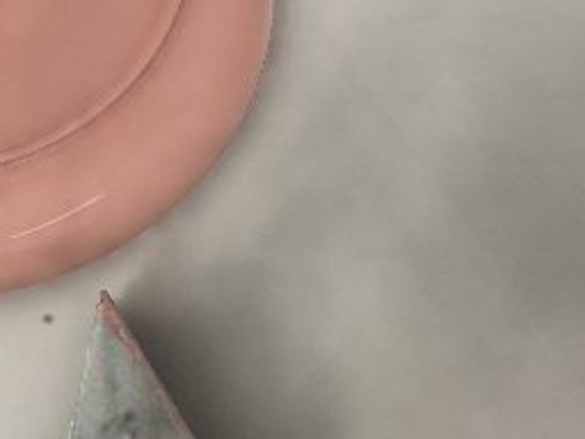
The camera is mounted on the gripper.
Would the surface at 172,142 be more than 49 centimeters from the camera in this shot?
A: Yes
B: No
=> B
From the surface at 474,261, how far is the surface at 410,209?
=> 2.3 centimeters
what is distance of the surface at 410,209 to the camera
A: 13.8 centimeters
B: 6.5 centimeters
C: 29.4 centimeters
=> C
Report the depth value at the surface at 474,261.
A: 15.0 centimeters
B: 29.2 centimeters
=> B
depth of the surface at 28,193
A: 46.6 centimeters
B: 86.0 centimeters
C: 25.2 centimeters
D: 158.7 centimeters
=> C
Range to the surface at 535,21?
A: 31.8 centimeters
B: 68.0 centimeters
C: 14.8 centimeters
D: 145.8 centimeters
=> A
